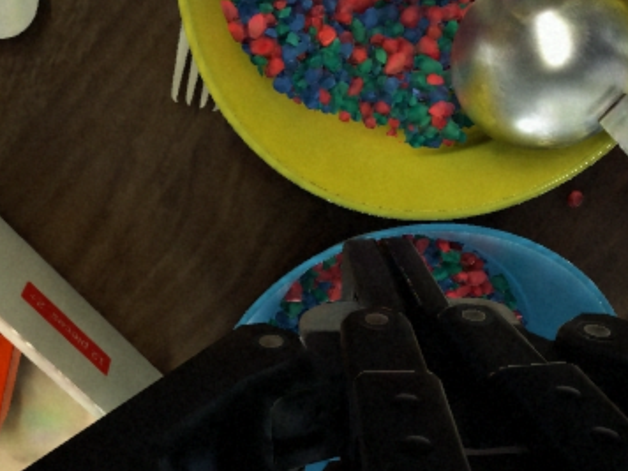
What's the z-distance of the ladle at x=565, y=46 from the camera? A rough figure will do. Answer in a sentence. It's about 25 centimetres away.
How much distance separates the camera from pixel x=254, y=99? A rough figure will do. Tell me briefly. 27 centimetres, roughly.
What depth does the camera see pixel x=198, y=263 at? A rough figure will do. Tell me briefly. Depth: 35 centimetres.
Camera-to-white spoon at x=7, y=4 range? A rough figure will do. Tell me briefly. 29 centimetres, roughly.
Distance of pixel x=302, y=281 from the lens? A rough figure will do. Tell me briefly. Around 35 centimetres.
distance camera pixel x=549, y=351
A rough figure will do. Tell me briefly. Maybe 13 centimetres.
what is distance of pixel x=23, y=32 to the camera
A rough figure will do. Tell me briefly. 30 centimetres.
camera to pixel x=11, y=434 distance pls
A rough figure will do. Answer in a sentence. That's 37 centimetres.
